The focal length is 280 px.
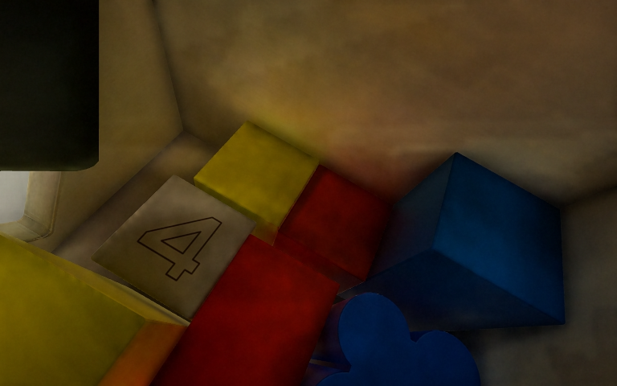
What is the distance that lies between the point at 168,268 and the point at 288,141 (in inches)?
2.10

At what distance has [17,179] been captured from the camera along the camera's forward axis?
0.363ft

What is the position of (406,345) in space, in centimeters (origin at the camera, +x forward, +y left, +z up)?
(6.3, -2.2, -3.5)

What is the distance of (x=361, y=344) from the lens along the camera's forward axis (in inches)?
2.39

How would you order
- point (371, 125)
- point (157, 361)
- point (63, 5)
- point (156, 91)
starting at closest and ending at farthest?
point (63, 5) → point (157, 361) → point (371, 125) → point (156, 91)

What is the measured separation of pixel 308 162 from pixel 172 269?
51 mm

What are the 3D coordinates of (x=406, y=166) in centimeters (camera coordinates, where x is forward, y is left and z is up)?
(8.0, -2.8, 0.8)

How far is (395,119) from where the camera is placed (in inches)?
2.75

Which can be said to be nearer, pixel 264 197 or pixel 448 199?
pixel 448 199

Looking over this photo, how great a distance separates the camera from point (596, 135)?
5.3cm

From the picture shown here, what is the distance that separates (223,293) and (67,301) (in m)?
0.037

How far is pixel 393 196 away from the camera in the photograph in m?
0.093

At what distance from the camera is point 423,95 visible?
0.062 m

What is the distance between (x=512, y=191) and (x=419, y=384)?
4.9 cm

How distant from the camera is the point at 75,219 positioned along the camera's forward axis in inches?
3.62

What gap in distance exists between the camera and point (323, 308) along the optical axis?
7.2cm
